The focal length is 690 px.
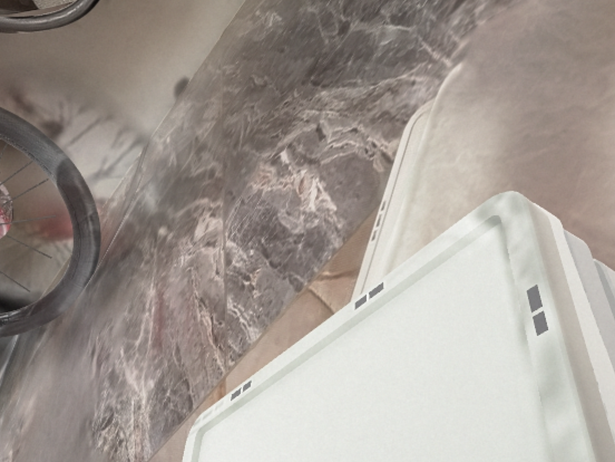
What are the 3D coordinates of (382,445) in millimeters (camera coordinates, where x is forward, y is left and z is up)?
(293, -32, -92)

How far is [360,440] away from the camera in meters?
0.31

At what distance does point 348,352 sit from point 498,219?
0.10m

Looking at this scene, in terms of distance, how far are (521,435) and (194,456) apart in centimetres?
25.3

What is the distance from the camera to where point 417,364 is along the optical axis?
0.30 meters

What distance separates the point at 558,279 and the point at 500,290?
0.081 ft

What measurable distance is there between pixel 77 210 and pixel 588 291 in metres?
1.29

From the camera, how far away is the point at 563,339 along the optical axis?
239 mm

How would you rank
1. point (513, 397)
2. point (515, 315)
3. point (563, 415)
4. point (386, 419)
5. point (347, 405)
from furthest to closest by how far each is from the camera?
point (347, 405) > point (386, 419) > point (515, 315) > point (513, 397) > point (563, 415)

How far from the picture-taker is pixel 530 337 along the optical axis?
250mm

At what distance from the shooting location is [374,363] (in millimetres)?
328

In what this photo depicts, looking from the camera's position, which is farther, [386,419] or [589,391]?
[386,419]

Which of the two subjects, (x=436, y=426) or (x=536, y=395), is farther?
(x=436, y=426)

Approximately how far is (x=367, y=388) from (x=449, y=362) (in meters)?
0.05

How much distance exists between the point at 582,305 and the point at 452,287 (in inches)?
2.17

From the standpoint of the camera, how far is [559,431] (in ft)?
0.72

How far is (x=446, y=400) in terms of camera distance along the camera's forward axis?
10.84 inches

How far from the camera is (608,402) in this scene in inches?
9.50

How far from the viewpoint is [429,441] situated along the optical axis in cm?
27.1

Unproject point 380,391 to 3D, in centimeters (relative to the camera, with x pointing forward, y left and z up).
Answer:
(31.3, -3.4, -7.3)

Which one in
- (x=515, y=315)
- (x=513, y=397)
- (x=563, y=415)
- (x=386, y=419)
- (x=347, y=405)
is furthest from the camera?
(x=347, y=405)

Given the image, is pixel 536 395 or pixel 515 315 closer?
pixel 536 395

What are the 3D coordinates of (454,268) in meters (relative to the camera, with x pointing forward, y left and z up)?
(0.315, -0.067, -0.017)
